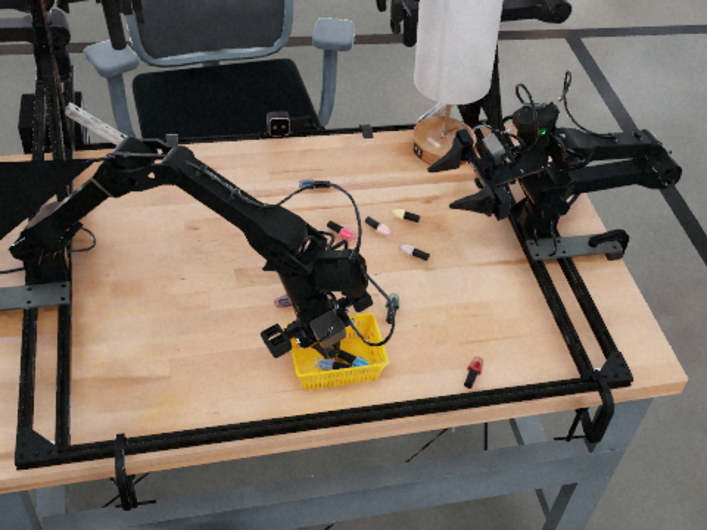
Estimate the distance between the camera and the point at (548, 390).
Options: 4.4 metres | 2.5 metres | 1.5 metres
1.5 metres
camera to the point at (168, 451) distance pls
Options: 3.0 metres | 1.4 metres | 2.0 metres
1.4 metres
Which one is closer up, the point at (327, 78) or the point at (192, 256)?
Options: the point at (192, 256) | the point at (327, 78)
the point at (192, 256)
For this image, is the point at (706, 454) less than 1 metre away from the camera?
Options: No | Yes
No
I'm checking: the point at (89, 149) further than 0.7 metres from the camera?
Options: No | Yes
Yes
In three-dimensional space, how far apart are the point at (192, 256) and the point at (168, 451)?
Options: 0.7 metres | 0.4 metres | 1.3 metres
0.4 metres
